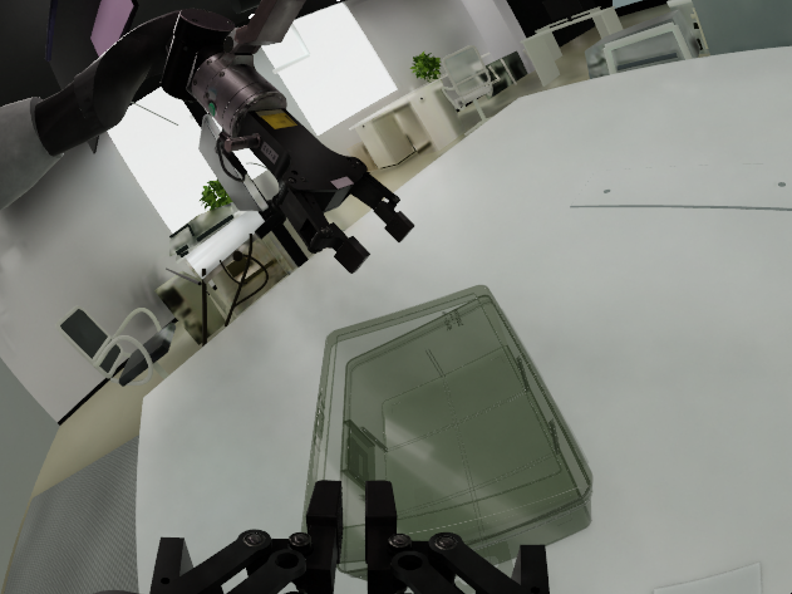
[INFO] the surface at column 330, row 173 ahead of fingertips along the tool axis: 17 centimetres
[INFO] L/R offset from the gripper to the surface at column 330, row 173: 2 centimetres left
